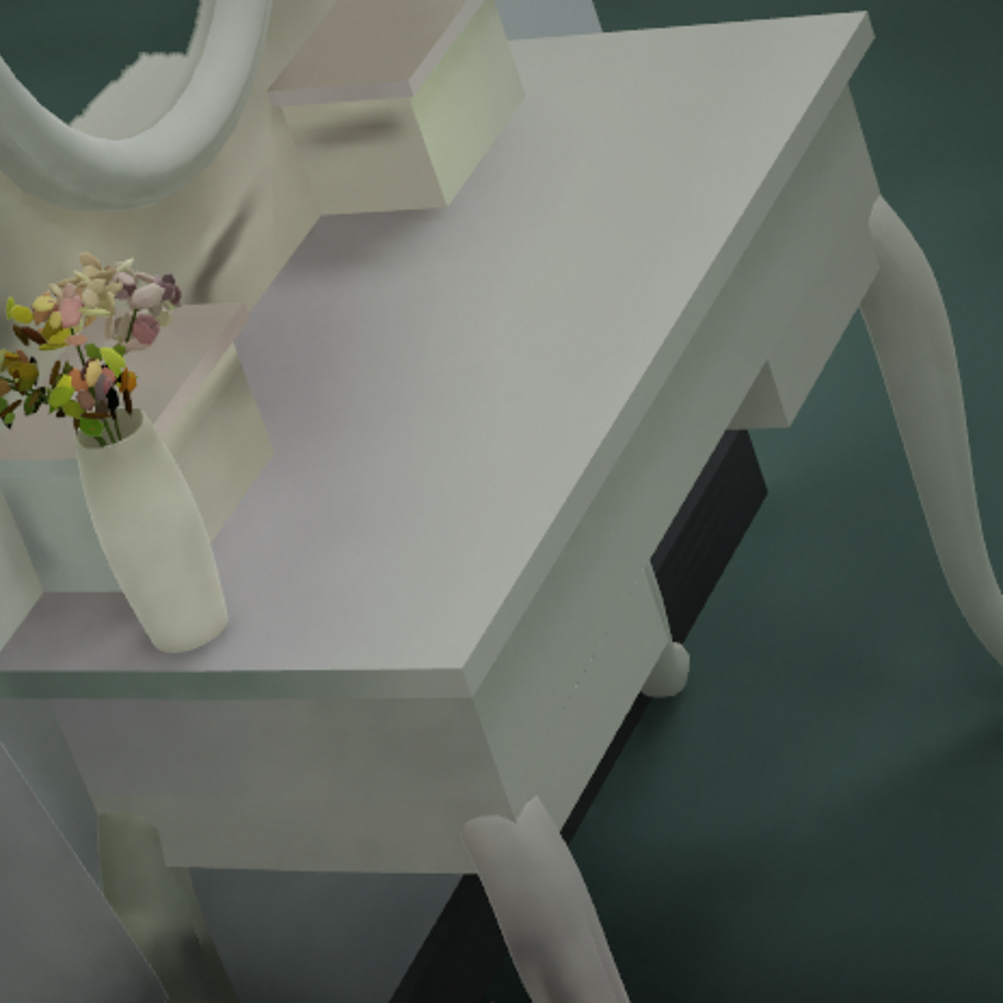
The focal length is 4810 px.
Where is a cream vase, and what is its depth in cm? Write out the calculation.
Pixel: (132, 493)
Endpoints: (104, 550), (198, 510)
Size in the image = √((198 − 104)² + (550 − 510)²) = 102 px
Real size ≈ 7.9 cm
Depth = focal length × real size ÷ size in the image = 4810 × 7.9 ÷ 102 = 372.5 cm
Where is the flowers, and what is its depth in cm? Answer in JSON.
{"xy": [135, 333], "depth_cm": 361.2}
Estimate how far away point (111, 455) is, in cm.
362.8
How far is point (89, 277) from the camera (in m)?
3.610
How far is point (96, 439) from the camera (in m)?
3.648
